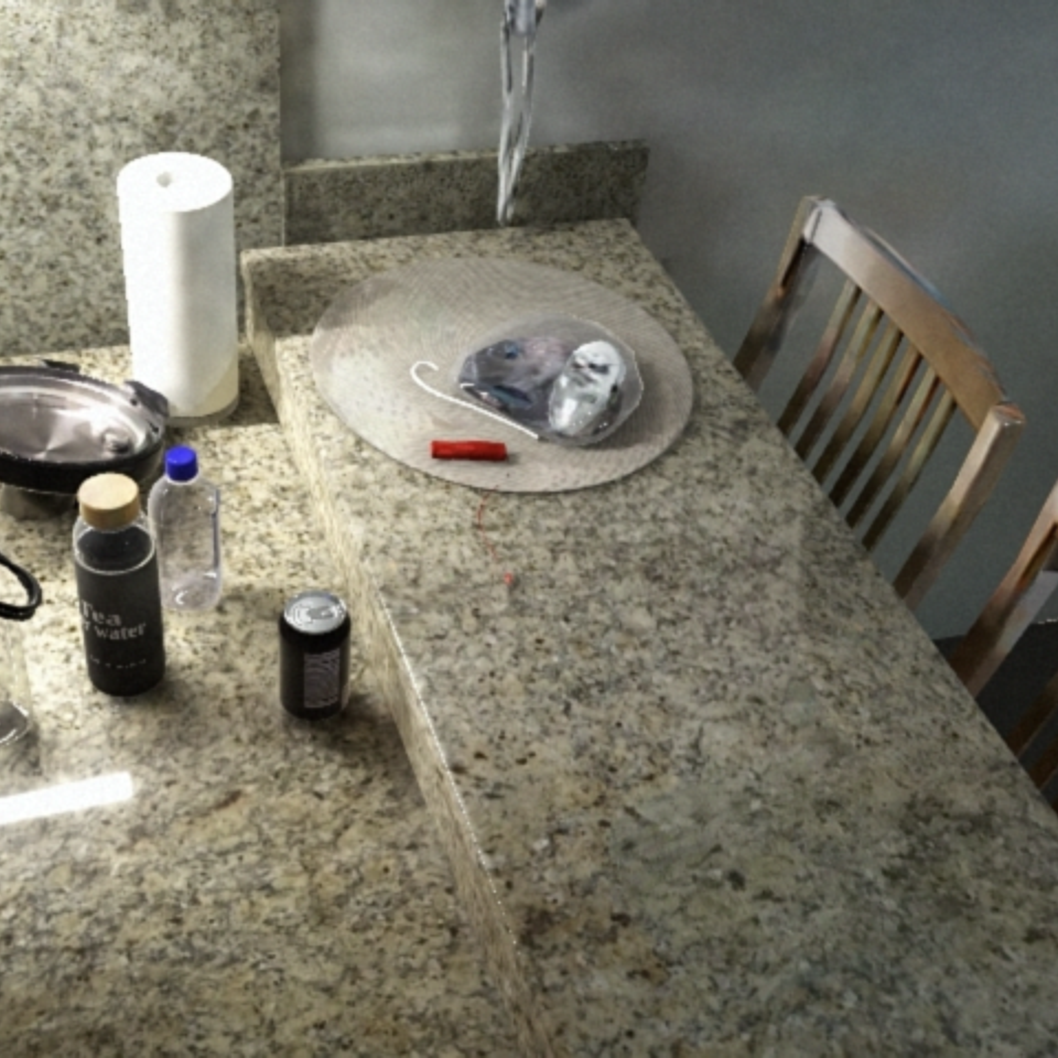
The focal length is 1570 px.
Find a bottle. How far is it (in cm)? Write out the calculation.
Pixel: (100, 560)
Endpoints: (79, 608), (160, 601)
Apparent span = sqrt((160 - 79)^2 + (608 - 601)^2) = 81 px
Real span: about 6.9 cm
Depth = focal length * real span / apparent span = 1570 * 6.9 / 81 = 133.7 cm
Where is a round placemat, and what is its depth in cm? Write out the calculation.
Pixel: (384, 314)
Endpoints: (311, 344), (691, 407)
Apparent span = sqrt((691 - 311)^2 + (407 - 344)^2) = 385 px
Real span: about 42.3 cm
Depth = focal length * real span / apparent span = 1570 * 42.3 / 385 = 172.5 cm
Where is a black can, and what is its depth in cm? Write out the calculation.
Pixel: (309, 684)
Endpoints: (315, 590), (315, 720)
Apparent span = 720 - 590 = 130 px
Real span: about 12.5 cm
Depth = focal length * real span / apparent span = 1570 * 12.5 / 130 = 151.0 cm
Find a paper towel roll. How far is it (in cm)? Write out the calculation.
Pixel: (177, 228)
Endpoints: (172, 152), (194, 416)
Apparent span = sqrt((194 - 172)^2 + (416 - 152)^2) = 265 px
Real span: about 29.0 cm
Depth = focal length * real span / apparent span = 1570 * 29.0 / 265 = 171.8 cm
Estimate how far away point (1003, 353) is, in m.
2.499
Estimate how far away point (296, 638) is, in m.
1.409
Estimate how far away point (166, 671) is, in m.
1.508
